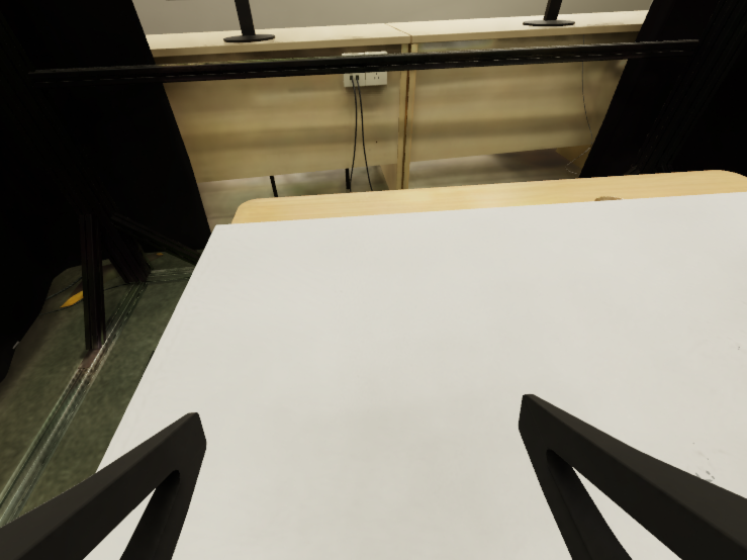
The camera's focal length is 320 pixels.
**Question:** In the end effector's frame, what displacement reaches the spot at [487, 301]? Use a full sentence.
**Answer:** Shift 12.2 centimeters to the right, 5.6 centimeters down and 18.8 centimeters forward.

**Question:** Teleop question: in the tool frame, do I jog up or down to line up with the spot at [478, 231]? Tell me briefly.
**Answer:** It's down.

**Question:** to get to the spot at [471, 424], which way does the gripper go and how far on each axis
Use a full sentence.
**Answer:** I can touch the spot at [471, 424] with my fingertips by moving 7.6 centimeters to the right, 9.5 centimeters down and 8.7 centimeters forward.

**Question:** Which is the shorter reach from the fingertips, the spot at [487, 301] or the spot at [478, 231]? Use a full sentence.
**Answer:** For the spot at [487, 301] versus the spot at [478, 231], the item nearer the tool tip is the spot at [487, 301].

